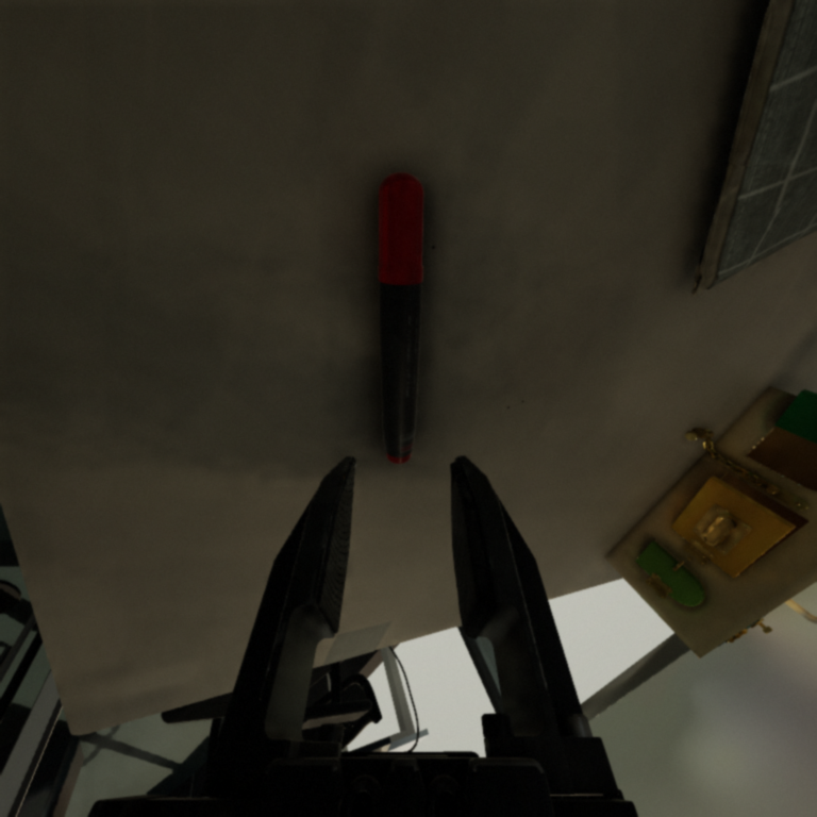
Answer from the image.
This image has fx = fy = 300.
true width of the black marker at column 405, row 343 = 1.7 cm
